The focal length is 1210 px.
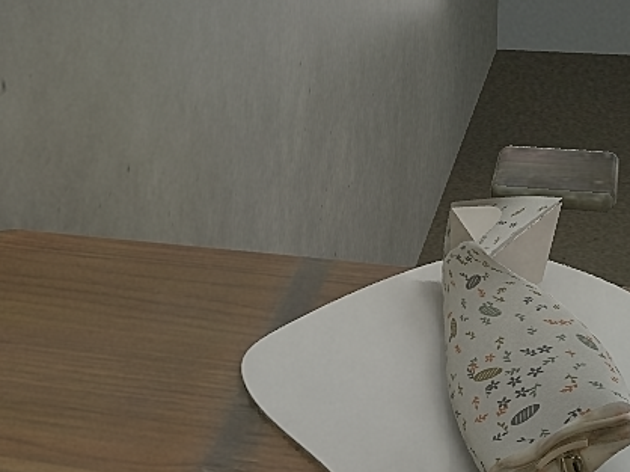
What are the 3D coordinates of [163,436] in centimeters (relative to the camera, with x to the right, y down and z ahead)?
(-7.4, 9.8, 58.6)

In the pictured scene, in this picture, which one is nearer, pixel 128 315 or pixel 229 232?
pixel 128 315

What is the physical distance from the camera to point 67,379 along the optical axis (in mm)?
630

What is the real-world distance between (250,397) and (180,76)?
21.19 inches

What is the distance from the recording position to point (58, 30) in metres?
0.855

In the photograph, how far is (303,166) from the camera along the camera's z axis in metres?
1.520

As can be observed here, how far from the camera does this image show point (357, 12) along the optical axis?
5.700 ft

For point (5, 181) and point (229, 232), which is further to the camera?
point (229, 232)

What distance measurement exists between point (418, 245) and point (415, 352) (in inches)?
69.69

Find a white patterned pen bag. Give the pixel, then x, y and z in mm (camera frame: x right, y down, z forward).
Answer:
(564, 407), at (108, 75, 527)

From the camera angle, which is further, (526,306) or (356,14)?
(356,14)

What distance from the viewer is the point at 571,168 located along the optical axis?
874 mm

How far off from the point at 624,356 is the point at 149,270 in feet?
0.915

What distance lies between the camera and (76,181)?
89.9 centimetres

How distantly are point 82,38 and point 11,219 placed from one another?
16.2 cm

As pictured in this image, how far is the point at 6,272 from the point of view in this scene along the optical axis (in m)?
0.728

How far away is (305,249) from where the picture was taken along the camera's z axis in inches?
61.40

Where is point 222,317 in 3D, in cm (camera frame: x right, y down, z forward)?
(-5.2, 4.6, 67.6)
